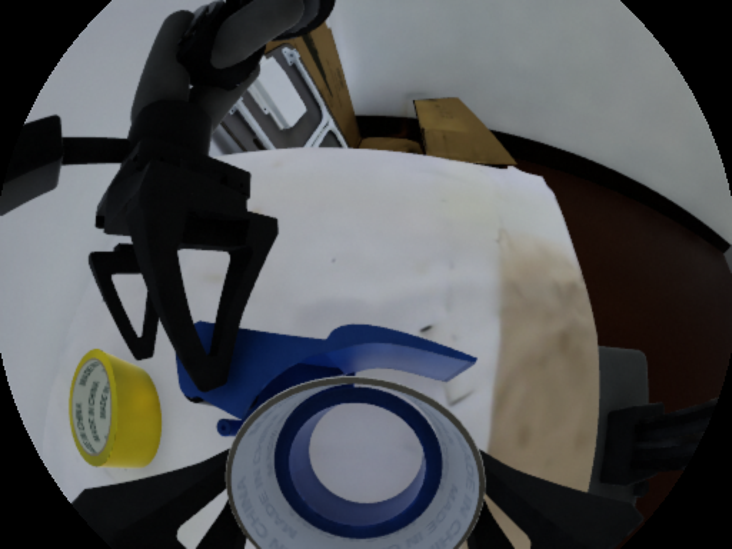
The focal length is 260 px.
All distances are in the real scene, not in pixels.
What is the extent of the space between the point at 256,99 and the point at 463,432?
662mm

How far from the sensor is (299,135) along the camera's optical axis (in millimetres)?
620

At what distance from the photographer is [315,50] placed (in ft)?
2.146

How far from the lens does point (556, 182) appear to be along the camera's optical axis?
952mm

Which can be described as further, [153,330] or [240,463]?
[153,330]

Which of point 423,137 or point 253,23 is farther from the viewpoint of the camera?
point 423,137

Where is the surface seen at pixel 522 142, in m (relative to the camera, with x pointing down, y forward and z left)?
(-0.633, 0.961, -0.749)

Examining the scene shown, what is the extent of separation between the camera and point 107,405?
0.132 metres

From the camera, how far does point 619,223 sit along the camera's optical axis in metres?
0.800

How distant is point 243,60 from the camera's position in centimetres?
10.5

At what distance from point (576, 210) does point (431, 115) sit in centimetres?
76.2

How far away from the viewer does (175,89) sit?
0.292ft

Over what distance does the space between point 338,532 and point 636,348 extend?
3.541 feet

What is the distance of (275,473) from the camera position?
0.087 metres

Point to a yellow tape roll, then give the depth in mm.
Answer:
(120, 398), 103 mm

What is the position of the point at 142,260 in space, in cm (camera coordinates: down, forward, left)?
(-0.5, 6.3, 7.5)

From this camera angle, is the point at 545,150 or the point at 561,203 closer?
the point at 561,203

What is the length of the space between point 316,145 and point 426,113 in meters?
0.481
